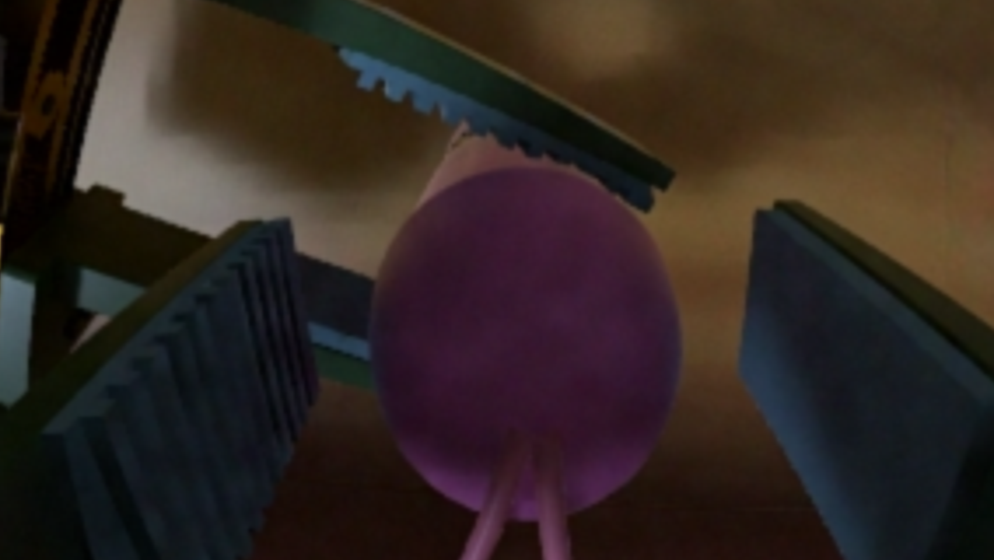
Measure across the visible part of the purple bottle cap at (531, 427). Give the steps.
Actual span ≈ 2.6 cm
Opposite edges: (406, 456), (675, 395)
Span in the image = √((675 − 406)² + (456 − 395)²) = 276 px
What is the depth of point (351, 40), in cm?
7.4
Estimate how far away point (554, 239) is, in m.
0.060
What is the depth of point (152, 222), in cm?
10.1
